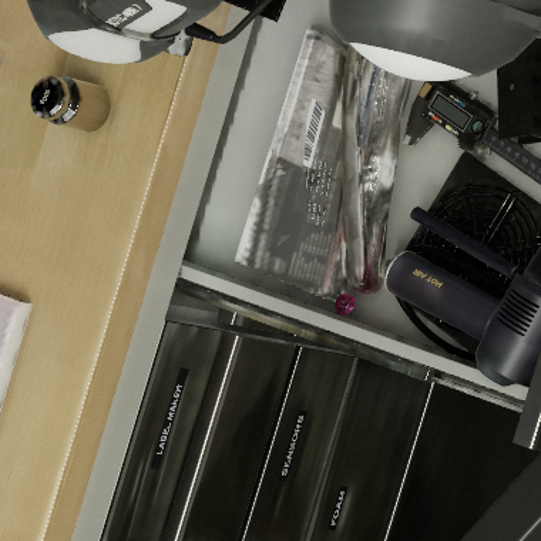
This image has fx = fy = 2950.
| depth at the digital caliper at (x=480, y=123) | 2.30 m |
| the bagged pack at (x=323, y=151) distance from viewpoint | 2.36 m |
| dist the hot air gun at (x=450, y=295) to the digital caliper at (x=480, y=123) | 0.14 m |
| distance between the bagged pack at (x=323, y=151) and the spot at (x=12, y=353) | 0.30 m |
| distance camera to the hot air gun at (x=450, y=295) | 2.25 m |
